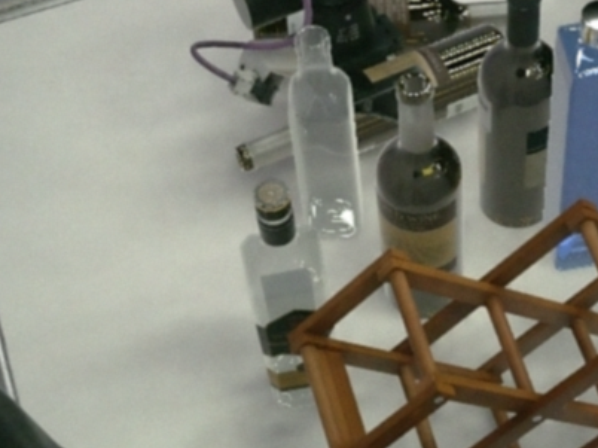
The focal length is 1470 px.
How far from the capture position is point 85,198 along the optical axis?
4.875ft

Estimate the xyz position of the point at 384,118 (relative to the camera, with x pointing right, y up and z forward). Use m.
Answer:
(0.082, 0.101, 1.411)

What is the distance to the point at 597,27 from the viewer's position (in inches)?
44.87

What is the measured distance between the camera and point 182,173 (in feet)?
4.899

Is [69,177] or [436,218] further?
[69,177]

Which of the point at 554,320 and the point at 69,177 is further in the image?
the point at 69,177

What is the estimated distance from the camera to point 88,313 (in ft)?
4.605

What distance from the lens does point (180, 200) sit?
1473mm

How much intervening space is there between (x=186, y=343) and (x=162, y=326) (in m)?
0.030

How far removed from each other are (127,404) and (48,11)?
0.519 m

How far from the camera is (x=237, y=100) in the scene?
1.544 metres

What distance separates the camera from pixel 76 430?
4.361 feet

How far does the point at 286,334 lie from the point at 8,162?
0.451m

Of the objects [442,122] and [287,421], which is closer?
[287,421]

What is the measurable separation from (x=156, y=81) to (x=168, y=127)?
67mm

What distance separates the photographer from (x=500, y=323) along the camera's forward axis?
116.5cm

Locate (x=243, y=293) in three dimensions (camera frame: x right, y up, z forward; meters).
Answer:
(-0.053, -0.067, 1.399)
